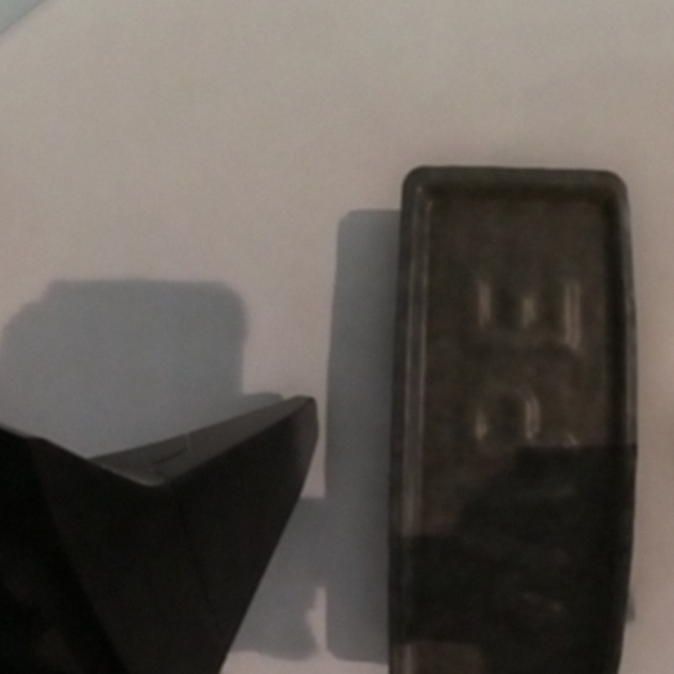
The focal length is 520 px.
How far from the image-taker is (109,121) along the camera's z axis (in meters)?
0.16

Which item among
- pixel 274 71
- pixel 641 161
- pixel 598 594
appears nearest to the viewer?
pixel 598 594

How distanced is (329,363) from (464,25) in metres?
0.11

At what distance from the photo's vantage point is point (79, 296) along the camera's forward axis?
6.26 inches

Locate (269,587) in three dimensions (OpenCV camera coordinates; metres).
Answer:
(-0.022, 0.071, 0.137)

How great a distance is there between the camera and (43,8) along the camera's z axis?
0.609 ft

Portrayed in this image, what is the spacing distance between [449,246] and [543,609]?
79 millimetres

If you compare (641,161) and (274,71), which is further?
(274,71)

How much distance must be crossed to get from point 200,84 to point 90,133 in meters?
0.05

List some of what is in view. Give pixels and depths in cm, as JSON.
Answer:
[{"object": "dark rectangular block", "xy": [497, 484], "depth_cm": 9.7}]

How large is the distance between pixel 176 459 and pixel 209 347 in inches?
2.95

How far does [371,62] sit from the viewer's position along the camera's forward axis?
14.3 cm

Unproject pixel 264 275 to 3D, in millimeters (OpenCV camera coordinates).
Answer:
(-20, -16, 144)

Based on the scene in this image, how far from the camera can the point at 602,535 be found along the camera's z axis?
0.09 metres

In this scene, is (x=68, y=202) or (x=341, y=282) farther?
(x=68, y=202)

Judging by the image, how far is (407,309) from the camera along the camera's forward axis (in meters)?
0.10

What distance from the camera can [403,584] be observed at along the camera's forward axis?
9.7 cm

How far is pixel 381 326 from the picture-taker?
5.31 inches
